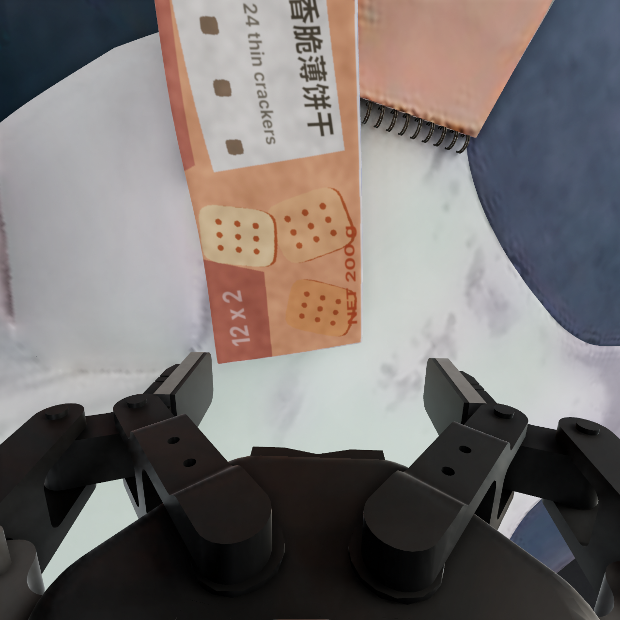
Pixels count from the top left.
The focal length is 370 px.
> Going 200 mm along the direction the fingers point: short of the spot at pixel [452, 209] still?
Nope
> State the lateral offset of the spot at pixel [452, 209] with respect to the gripper tips. In mm, please. Leave out the unit. Count right as positive.
+91
> Is the spot at pixel [96, 176] to the gripper's left or to its right?
left
> Can you confirm the spot at pixel [344, 266] lies to the right of the end effector?
Yep
> How far ahead of the fingertips, along the gripper's axis, is the spot at pixel [96, 176] (mm)? Leave out the unit.
84
